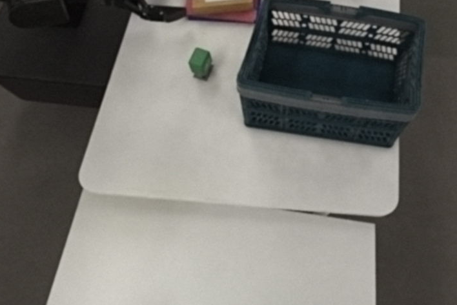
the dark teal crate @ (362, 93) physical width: 30.1 cm.
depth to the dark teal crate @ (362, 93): 81.4 cm.
